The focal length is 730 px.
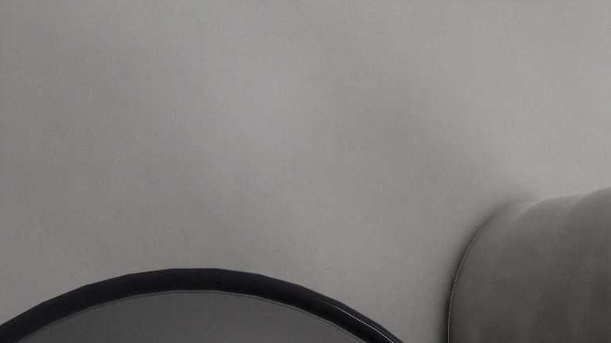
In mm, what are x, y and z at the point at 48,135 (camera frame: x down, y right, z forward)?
(-11, -81, 230)

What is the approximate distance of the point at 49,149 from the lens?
0.230m

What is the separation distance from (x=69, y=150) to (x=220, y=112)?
2.25 inches

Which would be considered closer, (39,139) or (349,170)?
(39,139)

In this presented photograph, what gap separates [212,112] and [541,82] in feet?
0.635

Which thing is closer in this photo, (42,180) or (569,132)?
(42,180)

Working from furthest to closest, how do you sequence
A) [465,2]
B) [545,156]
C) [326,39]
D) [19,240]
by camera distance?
[545,156] > [465,2] > [326,39] > [19,240]

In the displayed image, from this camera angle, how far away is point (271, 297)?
80mm

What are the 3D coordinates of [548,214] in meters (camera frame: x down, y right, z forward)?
(0.018, 0.104, 0.312)

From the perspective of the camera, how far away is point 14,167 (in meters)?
0.223

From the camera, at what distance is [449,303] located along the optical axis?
329mm

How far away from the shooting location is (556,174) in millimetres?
380

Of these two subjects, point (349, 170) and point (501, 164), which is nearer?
point (349, 170)

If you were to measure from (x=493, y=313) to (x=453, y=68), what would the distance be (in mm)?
114

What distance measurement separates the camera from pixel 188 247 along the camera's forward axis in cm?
25.5

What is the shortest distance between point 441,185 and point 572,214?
5.9cm

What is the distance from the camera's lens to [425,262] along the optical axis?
1.055 feet

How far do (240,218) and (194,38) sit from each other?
0.221ft

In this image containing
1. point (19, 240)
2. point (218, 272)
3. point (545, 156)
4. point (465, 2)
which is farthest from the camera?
point (545, 156)

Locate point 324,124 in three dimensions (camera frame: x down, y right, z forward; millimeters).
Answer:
(-19, 8, 293)

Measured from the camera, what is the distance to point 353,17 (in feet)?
1.002

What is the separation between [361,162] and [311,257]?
47 mm

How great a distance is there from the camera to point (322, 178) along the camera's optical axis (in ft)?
0.956
